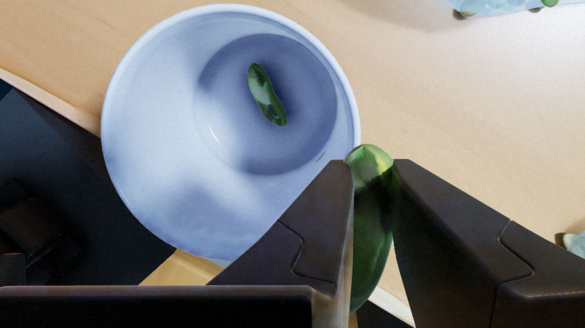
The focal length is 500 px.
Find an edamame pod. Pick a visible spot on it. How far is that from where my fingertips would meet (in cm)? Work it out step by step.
Where the fingertips would meet: pixel (366, 182), depth ≈ 10.9 cm
Edamame pod: pixel (256, 87), depth ≈ 27.1 cm
Ahead = object depth - fingertip depth = 27.1 - 10.9 = 16.2 cm
Right of the fingertips ≈ -3.5 cm
Down from the fingertips ≈ -3.6 cm
Total distance = sqrt(ahead^2 + right^2 + down^2) = sqrt(16.2^2 + (-3.5)^2 + (-3.6)^2) = 17.0 cm
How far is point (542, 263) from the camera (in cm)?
6.0
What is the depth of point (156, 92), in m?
0.211
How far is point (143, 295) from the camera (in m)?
0.034
